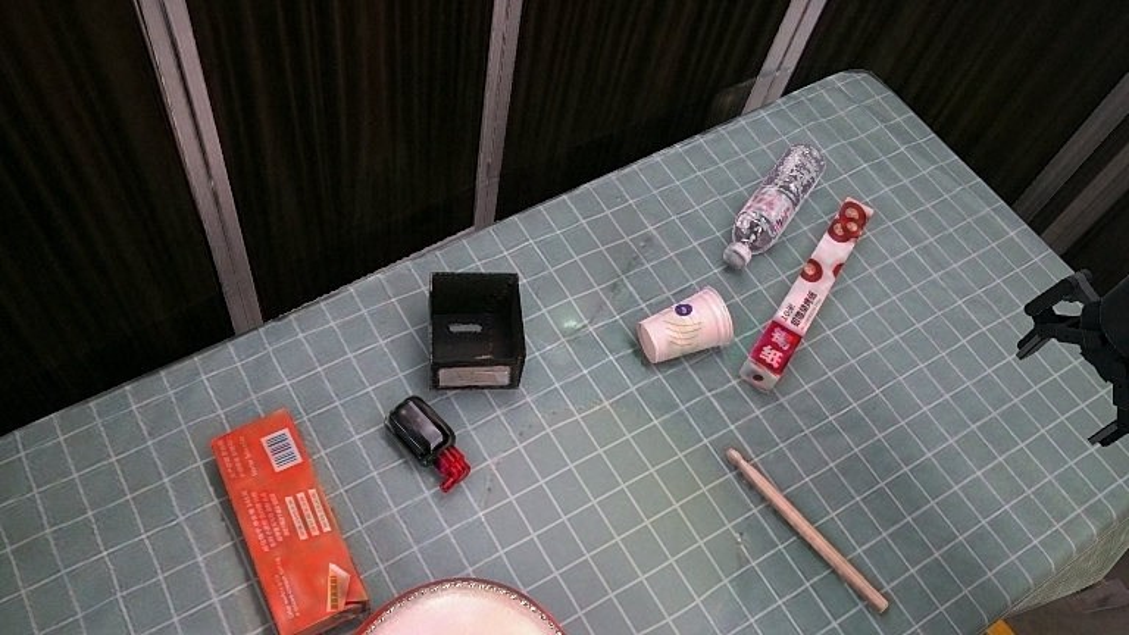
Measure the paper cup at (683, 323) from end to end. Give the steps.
Real span ≈ 11.5 cm
Edges: (638, 335), (728, 312)
Span in pixels = √((728 − 638)² + (335 − 312)²) = 93 px
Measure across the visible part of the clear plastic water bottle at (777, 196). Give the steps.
Real span ≈ 5.8 cm
Edges: (761, 184), (796, 210)
Span in pixels = √((796 − 761)² + (210 − 184)²) = 44 px
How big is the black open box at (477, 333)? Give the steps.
Real span ≈ 13.6 cm
Edges: (477, 272), (477, 389)
Span in pixels = 389 − 272 = 117 px
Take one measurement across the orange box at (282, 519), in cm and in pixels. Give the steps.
Real span ≈ 23.1 cm
Edges: (243, 426), (329, 627)
Span in pixels = √((329 − 243)² + (627 − 426)²) = 219 px
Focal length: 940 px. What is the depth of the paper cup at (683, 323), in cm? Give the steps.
Depth = focal length × real span / span in pixels = 940 × 11.5 / 93 = 116.2 cm
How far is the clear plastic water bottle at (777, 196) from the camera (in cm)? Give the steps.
Depth = focal length × real span / span in pixels = 940 × 5.8 / 44 = 123.9 cm
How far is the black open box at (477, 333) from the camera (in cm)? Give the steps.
Depth = focal length × real span / span in pixels = 940 × 13.6 / 117 = 109.3 cm
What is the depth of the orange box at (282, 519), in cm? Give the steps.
Depth = focal length × real span / span in pixels = 940 × 23.1 / 219 = 99.2 cm
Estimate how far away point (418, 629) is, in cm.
83.2
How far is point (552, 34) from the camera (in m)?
1.594
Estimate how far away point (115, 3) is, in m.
1.102
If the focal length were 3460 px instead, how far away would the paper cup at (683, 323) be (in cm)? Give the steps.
Depth = focal length × real span / span in pixels = 3460 × 11.5 / 93 = 427.8 cm
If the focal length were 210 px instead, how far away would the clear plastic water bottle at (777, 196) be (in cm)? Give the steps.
Depth = focal length × real span / span in pixels = 210 × 5.8 / 44 = 27.7 cm
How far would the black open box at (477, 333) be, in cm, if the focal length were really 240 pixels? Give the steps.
Depth = focal length × real span / span in pixels = 240 × 13.6 / 117 = 27.9 cm
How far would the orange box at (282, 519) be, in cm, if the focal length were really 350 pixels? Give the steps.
Depth = focal length × real span / span in pixels = 350 × 23.1 / 219 = 36.9 cm
